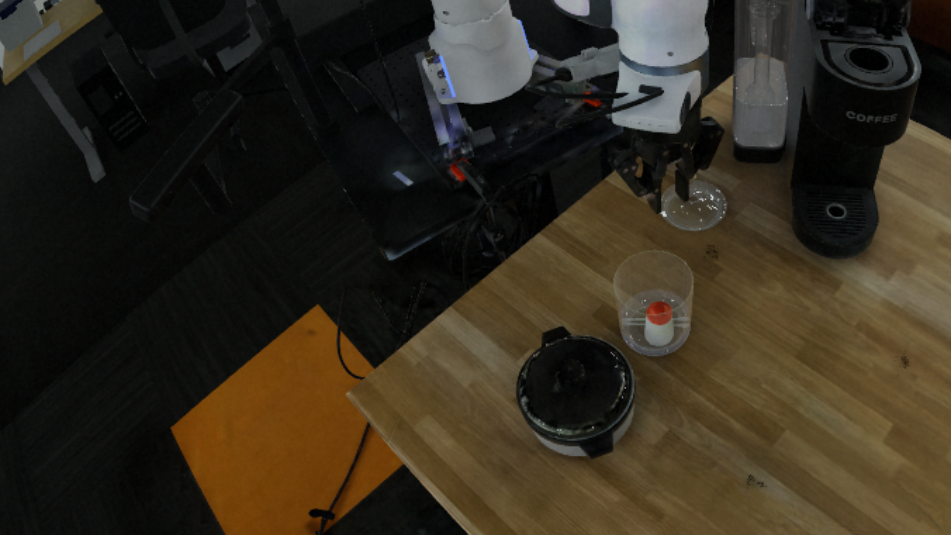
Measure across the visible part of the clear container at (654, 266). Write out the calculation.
True size ≈ 12.2 cm
Edges: (653, 250), (653, 356)
Apparent size = 356 - 250 = 106 px
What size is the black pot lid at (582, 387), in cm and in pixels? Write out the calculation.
True size ≈ 12.1 cm
Edges: (516, 387), (631, 387)
Apparent size = 631 - 516 = 115 px
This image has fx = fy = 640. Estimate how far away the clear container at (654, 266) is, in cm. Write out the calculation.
Distance from the camera = focal length × true size / apparent size = 640 × 12.2 / 106 = 73.7 cm
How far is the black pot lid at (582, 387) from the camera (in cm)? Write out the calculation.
Distance from the camera = focal length × true size / apparent size = 640 × 12.1 / 115 = 67.3 cm
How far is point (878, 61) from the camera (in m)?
0.622
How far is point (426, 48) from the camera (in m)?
1.237
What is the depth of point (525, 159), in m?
0.985
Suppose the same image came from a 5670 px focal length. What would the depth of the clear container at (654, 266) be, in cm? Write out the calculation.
Distance from the camera = focal length × true size / apparent size = 5670 × 12.2 / 106 = 652.6 cm
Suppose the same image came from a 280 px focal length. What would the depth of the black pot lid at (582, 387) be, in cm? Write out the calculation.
Distance from the camera = focal length × true size / apparent size = 280 × 12.1 / 115 = 29.5 cm
